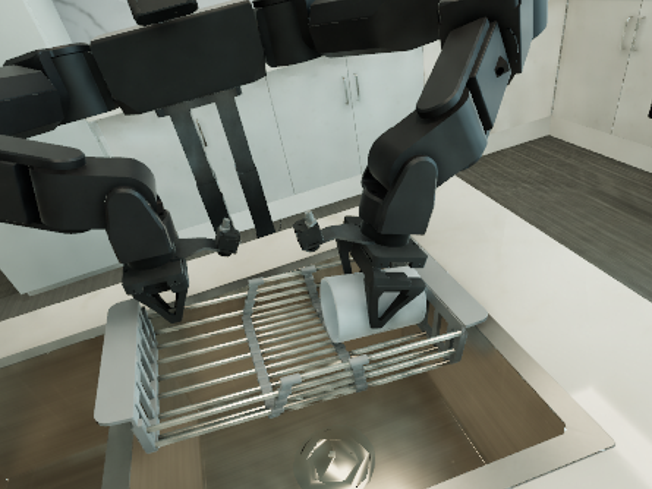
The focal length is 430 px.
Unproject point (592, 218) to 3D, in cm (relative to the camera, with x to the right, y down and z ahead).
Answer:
(117.2, -9.1, 194.4)

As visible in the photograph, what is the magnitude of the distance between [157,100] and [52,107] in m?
0.158

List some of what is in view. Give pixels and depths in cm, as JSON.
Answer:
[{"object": "cupboard door", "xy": [309, 135], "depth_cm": 232.8}, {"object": "metal dish rack", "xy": [116, 384], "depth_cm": 40.4}]

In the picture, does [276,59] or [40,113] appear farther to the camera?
[276,59]

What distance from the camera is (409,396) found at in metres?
0.643

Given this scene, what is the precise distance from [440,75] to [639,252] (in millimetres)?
1675

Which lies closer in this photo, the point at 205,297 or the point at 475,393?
the point at 475,393

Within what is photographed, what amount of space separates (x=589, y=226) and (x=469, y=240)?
1605 mm

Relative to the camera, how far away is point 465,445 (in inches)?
21.95

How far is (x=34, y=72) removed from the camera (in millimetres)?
655

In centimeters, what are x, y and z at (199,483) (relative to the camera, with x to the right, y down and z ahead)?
(-18.0, 34.4, 56.3)

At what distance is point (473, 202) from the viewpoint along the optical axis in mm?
687

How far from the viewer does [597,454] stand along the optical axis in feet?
1.064

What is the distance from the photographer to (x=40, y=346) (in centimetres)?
57.4

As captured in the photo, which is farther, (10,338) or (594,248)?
(594,248)

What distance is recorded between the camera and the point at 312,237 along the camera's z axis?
453 millimetres

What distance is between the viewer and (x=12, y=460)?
0.623 metres

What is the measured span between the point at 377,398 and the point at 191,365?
0.296 m
